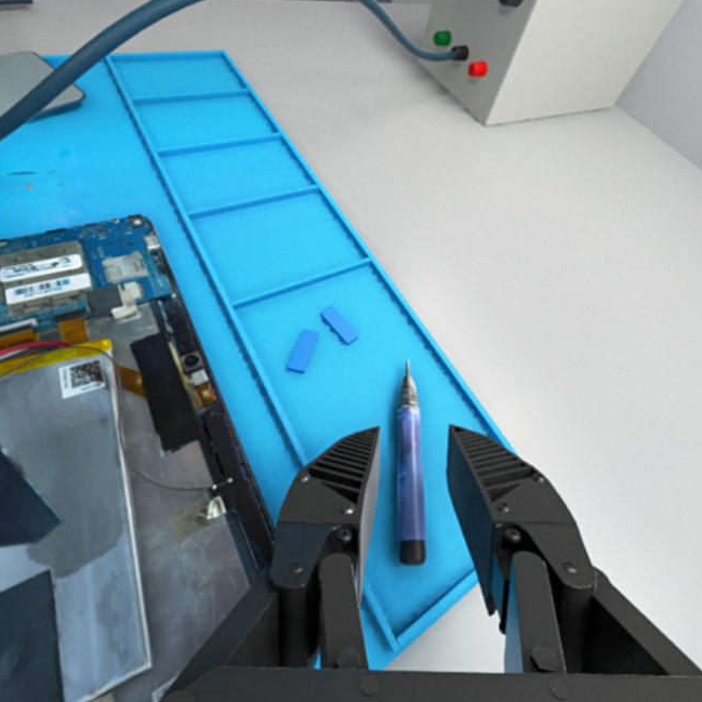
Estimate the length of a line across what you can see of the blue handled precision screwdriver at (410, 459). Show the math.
True size ≈ 9.2 cm
Edges: (409, 363), (412, 565)
Size in pixels = √((412 − 409)² + (565 − 363)²) = 202 px
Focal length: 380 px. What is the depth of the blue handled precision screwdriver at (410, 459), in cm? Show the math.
Depth = focal length × true size / size in pixels = 380 × 9.2 / 202 = 17.3 cm
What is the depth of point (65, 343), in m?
0.171
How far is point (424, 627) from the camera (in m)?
0.151
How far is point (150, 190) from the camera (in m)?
0.244
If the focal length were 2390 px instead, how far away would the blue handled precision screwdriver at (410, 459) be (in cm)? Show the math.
Depth = focal length × true size / size in pixels = 2390 × 9.2 / 202 = 108.9 cm
